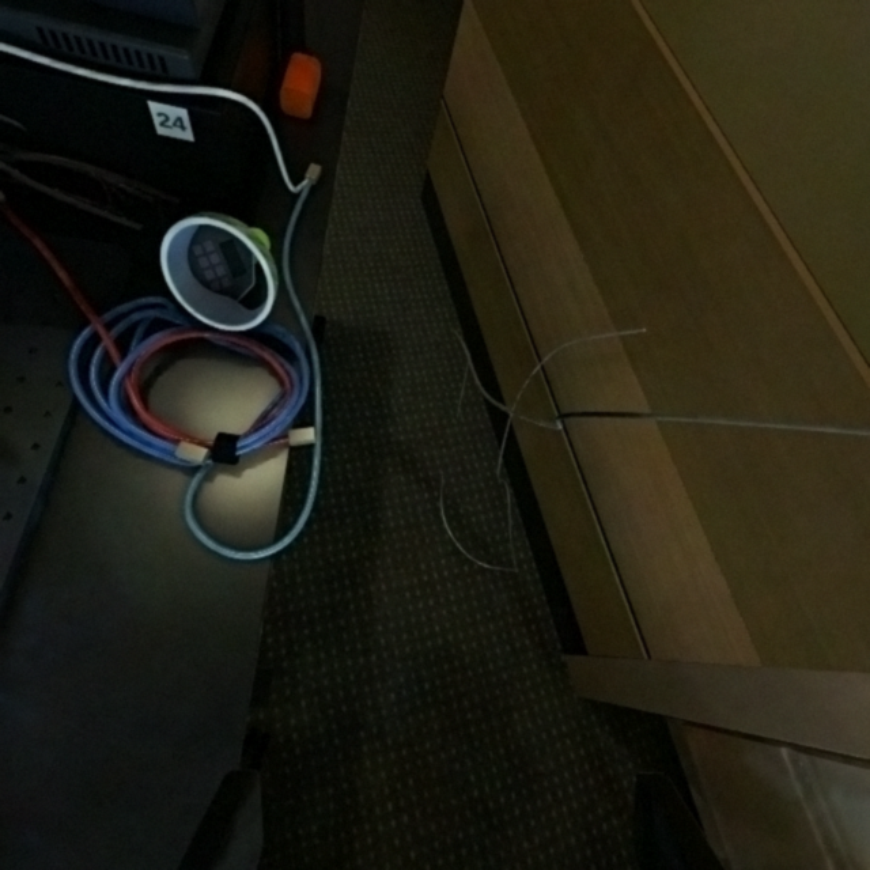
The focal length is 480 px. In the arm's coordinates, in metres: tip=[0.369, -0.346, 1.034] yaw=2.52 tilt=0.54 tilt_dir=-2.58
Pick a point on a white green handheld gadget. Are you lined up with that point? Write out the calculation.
White green handheld gadget: pixel (215, 280)
Spot straight below the gripper: (333, 653)
Error right in the picture: about -0.147 m
Error up in the picture: about 0.314 m
Picture right, in the arm's axes = (cos(yaw), sin(yaw)) = (cos(2.52), sin(2.52)) = (-0.813, 0.582)
Picture up, in the arm's axes = (-sin(yaw), cos(yaw)) = (-0.582, -0.813)
Move = error right * picture right + error up * picture up = -0.147 * (-0.813, 0.582) + 0.314 * (-0.582, -0.813) = (-0.063, -0.341) m
New position = tip + move = (0.369, -0.346) + (-0.063, -0.341) = (0.306, -0.687) m
Distance to move = sqrt((-0.063)^2 + (-0.341)^2) = 0.347 m
Lined up (within 0.02 m)? 0.347 >= 0.02, so no
